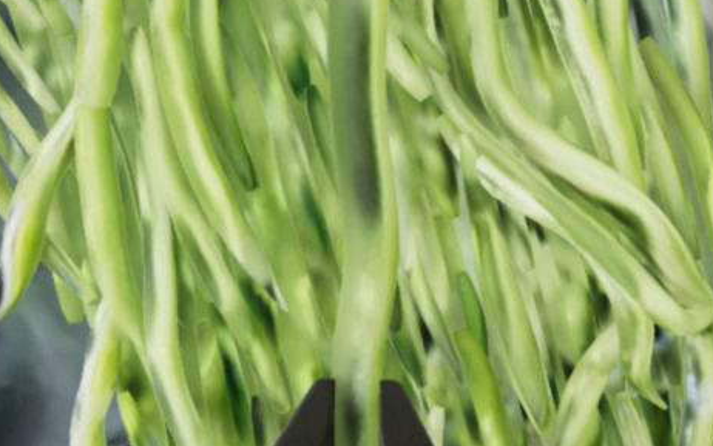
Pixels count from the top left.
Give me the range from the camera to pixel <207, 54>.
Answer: About 15.6 cm
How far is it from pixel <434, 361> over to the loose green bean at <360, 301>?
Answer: About 9.3 cm
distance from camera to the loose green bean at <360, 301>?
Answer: About 10.2 cm
